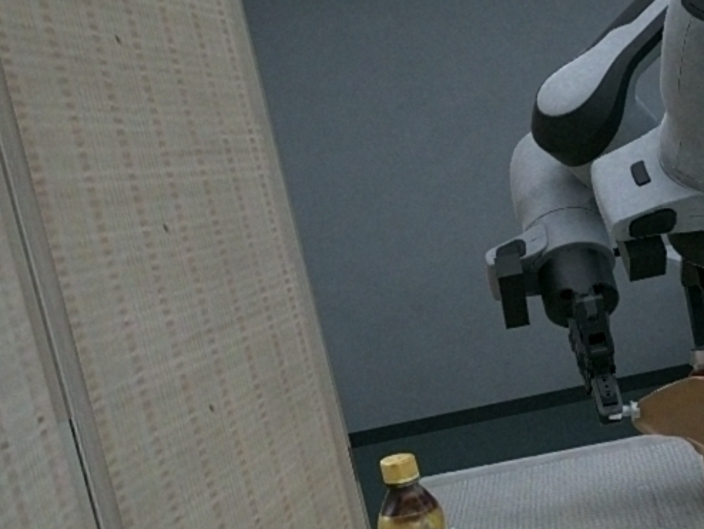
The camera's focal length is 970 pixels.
How far is the brown pouch at pixel (696,415) away from the point at (646,445)?
1. 58.6 cm
2. 28.7 cm
3. 119.3 cm
=> 1.
How far does the point at (577,134) sit from the point at (575,144)?
1. 2.1 cm
2. 1.0 cm
=> 2.
Please compare the brown pouch at pixel (696,415) and the point at (646,445) and say which is nearer to the camera.
1. the point at (646,445)
2. the brown pouch at pixel (696,415)
=> 2.
Of the two, the point at (577,134) and the point at (590,509), which is closest to the camera?
1. the point at (577,134)
2. the point at (590,509)
=> 1.
how far away is the point at (565,270) from the camera in this shot
1. 42.9 cm
2. 93.8 cm
=> 2.
